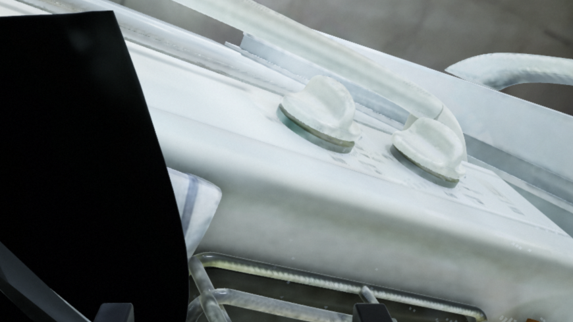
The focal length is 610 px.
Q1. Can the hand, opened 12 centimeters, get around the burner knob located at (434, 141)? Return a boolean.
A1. true

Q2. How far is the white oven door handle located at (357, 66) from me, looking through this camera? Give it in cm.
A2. 43.6 centimeters

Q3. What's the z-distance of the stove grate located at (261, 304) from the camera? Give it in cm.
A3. 27.6 centimeters

